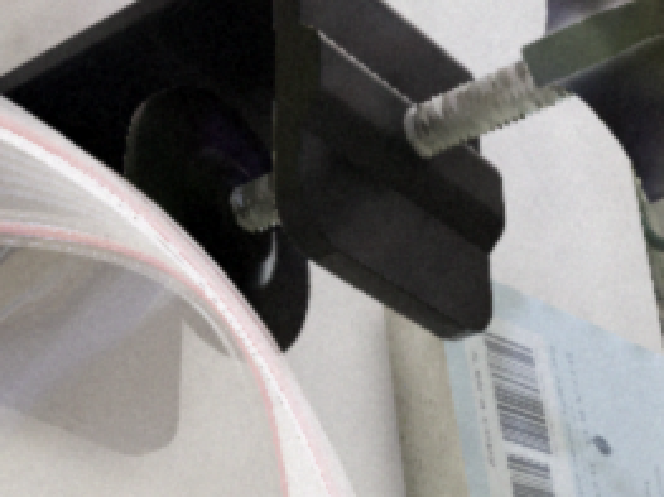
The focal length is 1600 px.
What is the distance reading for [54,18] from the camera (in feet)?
0.963

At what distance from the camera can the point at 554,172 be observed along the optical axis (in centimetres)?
44.4

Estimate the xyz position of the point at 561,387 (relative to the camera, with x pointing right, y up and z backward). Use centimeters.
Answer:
(5.4, -3.2, -37.2)

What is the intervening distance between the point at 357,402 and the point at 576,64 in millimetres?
148

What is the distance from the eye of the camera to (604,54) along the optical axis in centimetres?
19.3

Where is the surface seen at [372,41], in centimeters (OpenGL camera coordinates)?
(0.6, 3.1, -23.8)

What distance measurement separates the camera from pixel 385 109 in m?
0.227

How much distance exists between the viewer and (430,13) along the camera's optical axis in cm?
41.5

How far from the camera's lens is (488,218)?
24.2 centimetres

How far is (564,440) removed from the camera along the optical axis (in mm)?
364

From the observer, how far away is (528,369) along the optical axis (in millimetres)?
362

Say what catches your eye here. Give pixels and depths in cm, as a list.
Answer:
- black clamp (372,119): 22.3 cm
